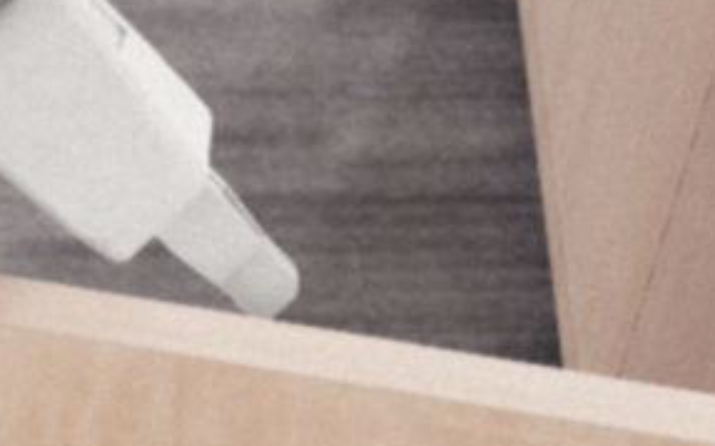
(1) please estimate depth for the spot at pixel (332, 125)
Solution: 2.19 metres.
(2) At what distance from the camera does the spot at pixel (38, 302) appear?
Solution: 1.10 metres.
(3) Work out how far the spot at pixel (183, 63) is from the camera's viewpoint.
Solution: 2.20 metres.
(4) What's the range from the camera to the spot at pixel (397, 300)?
Solution: 2.13 metres.
